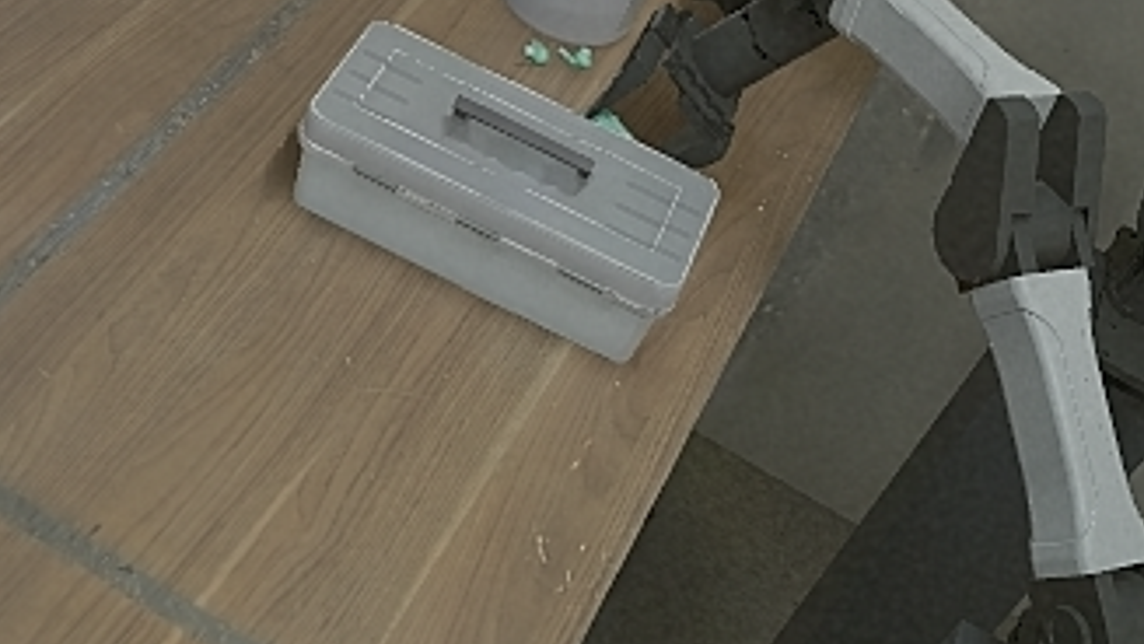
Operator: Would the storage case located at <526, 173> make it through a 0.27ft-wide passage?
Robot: no
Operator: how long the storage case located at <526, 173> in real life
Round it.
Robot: 1ft
